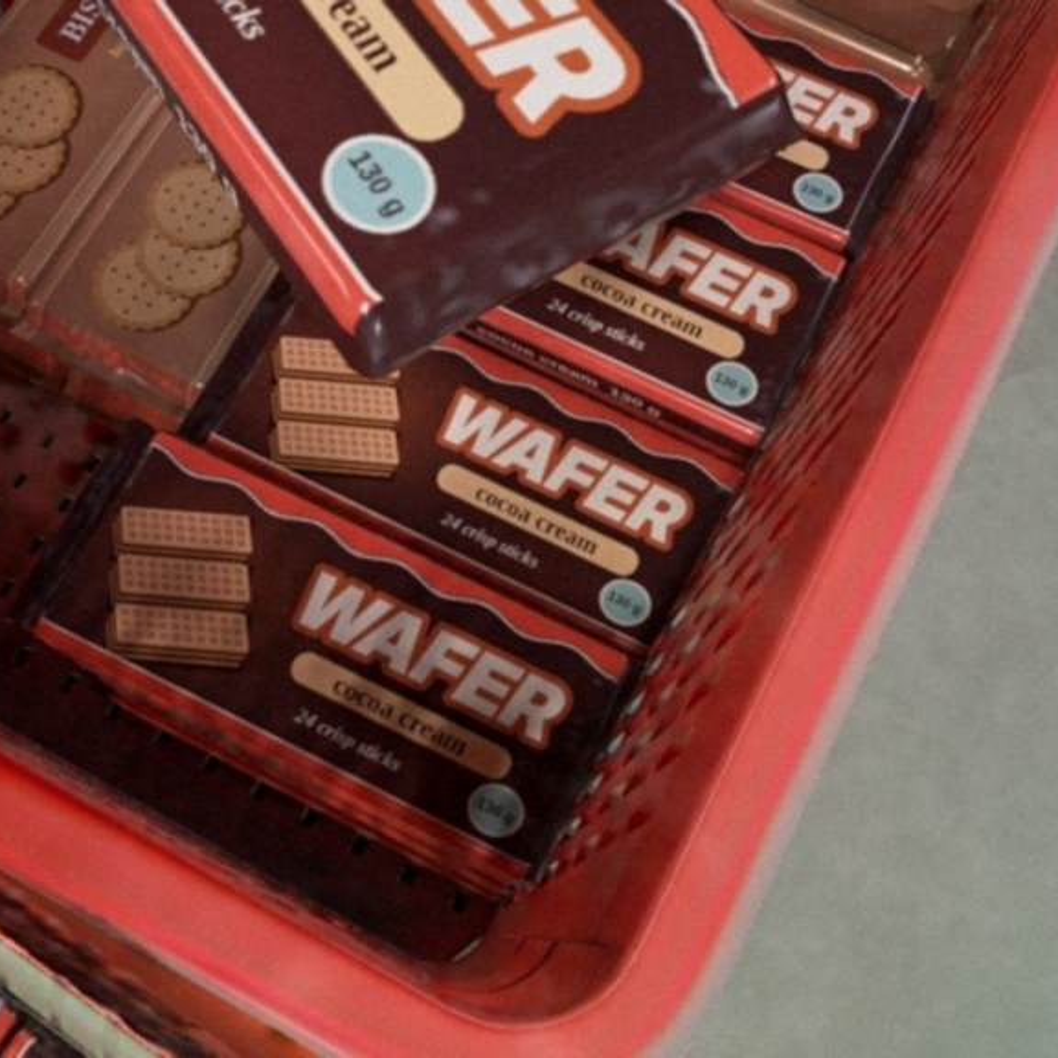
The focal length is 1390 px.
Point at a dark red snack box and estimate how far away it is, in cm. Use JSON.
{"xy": [399, 700], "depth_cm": 46.8}
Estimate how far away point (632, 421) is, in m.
0.528
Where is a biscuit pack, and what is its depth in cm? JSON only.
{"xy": [19, 151], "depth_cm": 57.2}
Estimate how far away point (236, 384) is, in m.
0.538
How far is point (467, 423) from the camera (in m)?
0.527
